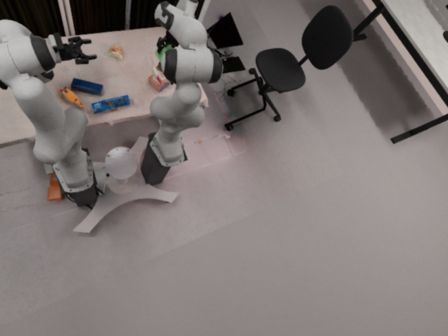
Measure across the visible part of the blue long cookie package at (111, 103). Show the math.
Actual size ≈ 20.9 cm
Endpoints: (92, 109), (129, 98)
Size in the image = √((129 - 92)² + (109 - 98)²) = 39 px
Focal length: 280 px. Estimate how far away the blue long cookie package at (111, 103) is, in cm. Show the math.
Distance = focal length × actual size / size in the image = 280 × 20.9 / 39 = 150.1 cm
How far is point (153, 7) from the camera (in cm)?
217.9
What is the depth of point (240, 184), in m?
2.418
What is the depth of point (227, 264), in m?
2.141
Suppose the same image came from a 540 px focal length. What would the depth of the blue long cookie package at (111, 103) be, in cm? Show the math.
Distance = focal length × actual size / size in the image = 540 × 20.9 / 39 = 289.4 cm
